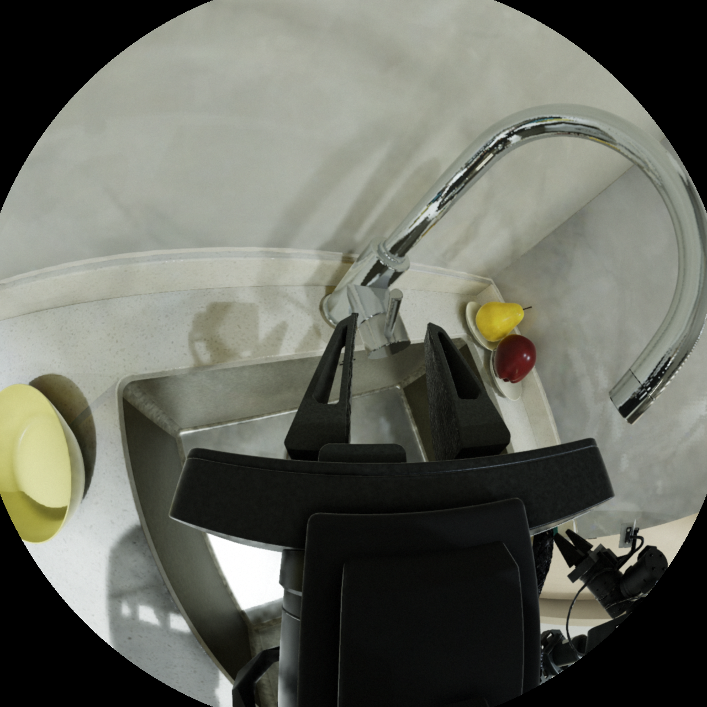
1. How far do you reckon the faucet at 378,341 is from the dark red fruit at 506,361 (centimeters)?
Estimated: 28.1 cm.
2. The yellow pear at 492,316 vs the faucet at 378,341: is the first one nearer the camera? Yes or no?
no
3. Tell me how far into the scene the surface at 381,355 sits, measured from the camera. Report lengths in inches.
Depth: 10.0 in.
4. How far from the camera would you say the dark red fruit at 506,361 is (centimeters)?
Looks like 38.4 cm.
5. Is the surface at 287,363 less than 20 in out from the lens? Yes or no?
yes
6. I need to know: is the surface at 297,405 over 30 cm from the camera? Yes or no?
yes
